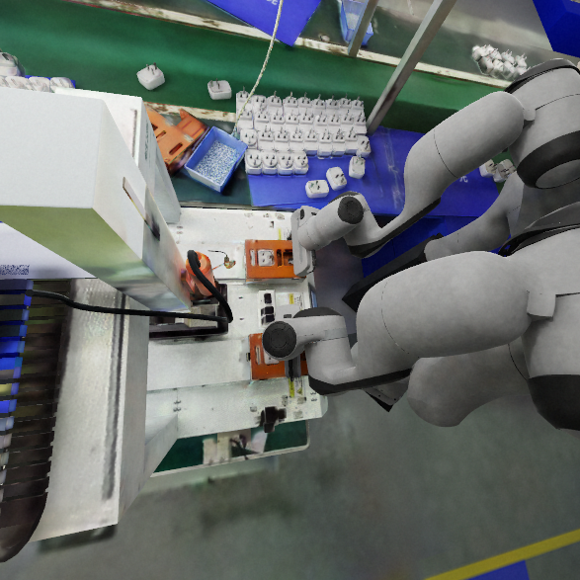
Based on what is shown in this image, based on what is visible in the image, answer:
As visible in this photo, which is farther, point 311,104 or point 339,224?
point 311,104

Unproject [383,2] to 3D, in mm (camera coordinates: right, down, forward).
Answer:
(489, -1498, 1357)

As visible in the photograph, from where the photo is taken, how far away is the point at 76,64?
0.902m

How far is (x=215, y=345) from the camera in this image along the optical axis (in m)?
0.767

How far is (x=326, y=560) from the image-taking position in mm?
1301

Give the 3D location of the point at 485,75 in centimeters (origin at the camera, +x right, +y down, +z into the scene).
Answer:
(104.8, -114.7, 138.1)

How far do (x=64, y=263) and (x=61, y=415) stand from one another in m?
0.212

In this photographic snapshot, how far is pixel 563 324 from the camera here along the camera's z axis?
8.00 inches

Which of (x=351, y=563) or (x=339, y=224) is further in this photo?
(x=351, y=563)

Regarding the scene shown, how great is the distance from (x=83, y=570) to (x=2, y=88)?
5.905 feet

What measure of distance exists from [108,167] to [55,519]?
1.443ft

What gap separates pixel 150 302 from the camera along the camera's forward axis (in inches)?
17.55

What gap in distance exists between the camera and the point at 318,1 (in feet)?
4.053

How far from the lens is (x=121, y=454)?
1.174 ft

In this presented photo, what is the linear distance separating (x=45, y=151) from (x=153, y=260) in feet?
0.459

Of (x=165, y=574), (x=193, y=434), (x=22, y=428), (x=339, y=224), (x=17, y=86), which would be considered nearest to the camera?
(x=22, y=428)

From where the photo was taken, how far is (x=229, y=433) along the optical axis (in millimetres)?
859
